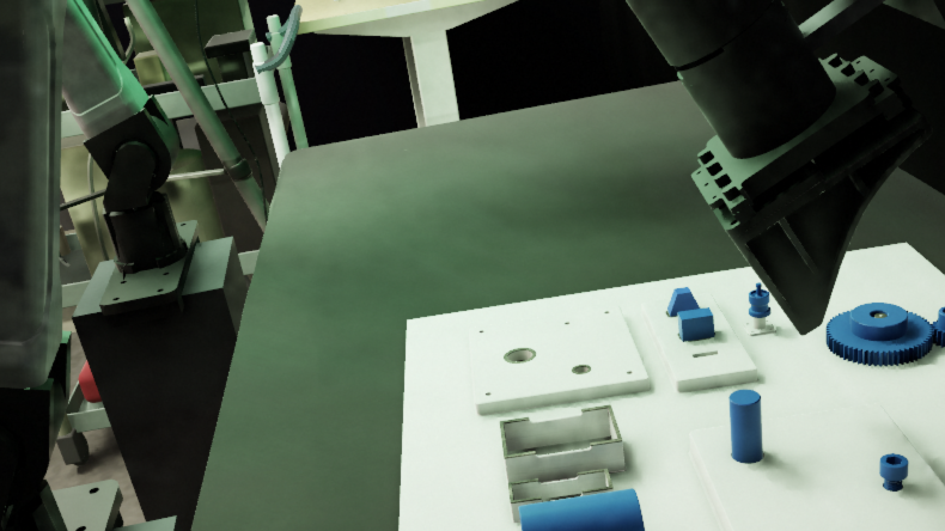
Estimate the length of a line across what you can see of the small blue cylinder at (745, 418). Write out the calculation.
Physical size ~ 3.9 cm
Opposite edges: (744, 390), (748, 463)
Size in the image = sqrt((748 - 744)**2 + (463 - 390)**2) = 73 px
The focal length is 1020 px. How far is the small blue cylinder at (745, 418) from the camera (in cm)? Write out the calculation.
Depth = focal length * physical size / size in the image = 1020 * 3.9 / 73 = 54.5 cm
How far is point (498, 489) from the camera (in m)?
0.571
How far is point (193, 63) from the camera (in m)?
2.048
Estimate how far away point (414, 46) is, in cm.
230.3
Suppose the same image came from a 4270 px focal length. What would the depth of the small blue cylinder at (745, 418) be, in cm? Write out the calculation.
Depth = focal length * physical size / size in the image = 4270 * 3.9 / 73 = 228.1 cm
